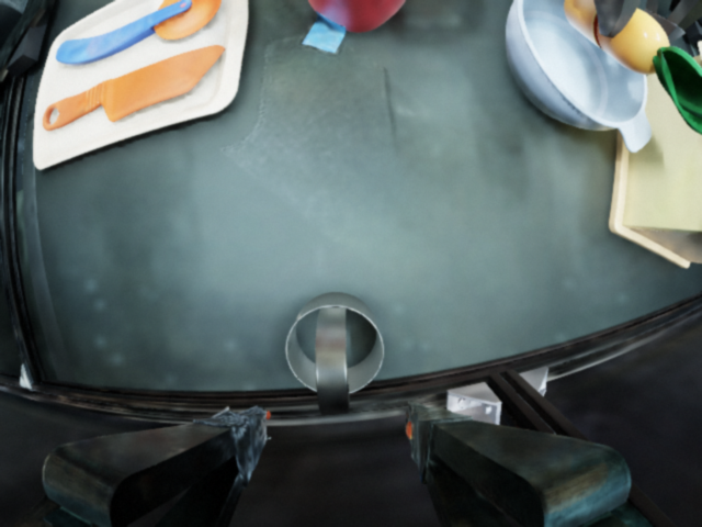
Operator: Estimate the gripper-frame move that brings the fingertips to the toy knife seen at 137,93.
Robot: left: 15.2cm, then up: 17.0cm, then forward: 8.9cm
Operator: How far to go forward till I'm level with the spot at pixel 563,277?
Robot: roughly 10.3cm
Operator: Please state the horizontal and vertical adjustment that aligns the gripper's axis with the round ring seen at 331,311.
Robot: left: 0.5cm, then up: 2.3cm
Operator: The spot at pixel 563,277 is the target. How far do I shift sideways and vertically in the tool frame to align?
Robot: right: 16.7cm, then up: 3.2cm
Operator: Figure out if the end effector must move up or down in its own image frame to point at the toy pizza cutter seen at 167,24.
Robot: up
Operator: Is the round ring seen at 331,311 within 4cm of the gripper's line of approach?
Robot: yes
